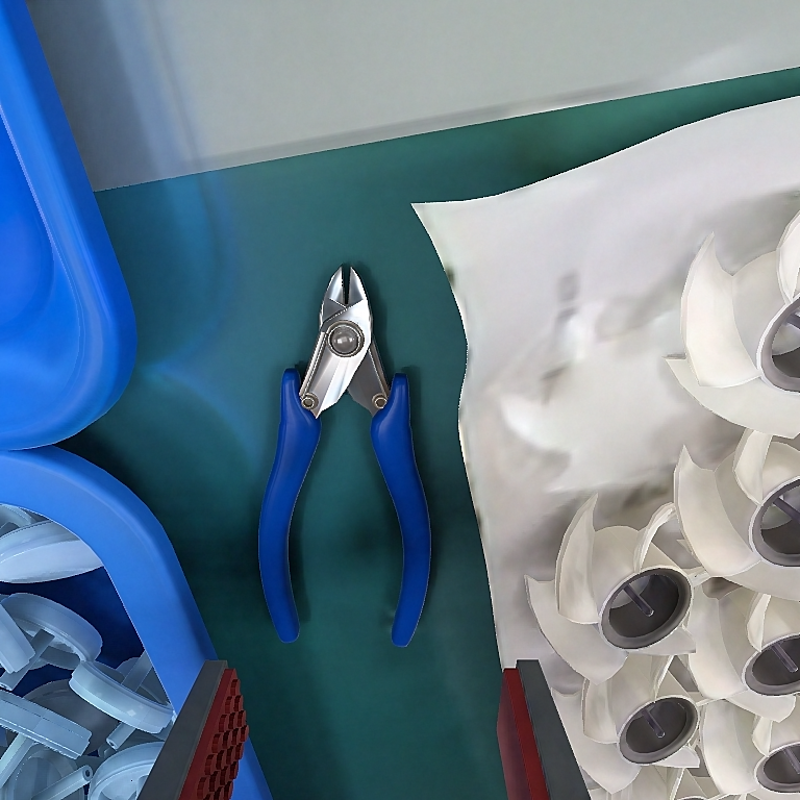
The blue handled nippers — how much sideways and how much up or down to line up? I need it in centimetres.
0.8 left, 7.3 up
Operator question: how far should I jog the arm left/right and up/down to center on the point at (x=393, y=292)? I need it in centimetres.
0.4 right, 8.1 up
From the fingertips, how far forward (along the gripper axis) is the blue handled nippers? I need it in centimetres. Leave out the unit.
4.0
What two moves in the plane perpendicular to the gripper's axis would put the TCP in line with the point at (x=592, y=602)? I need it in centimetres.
4.9 right, 2.1 up
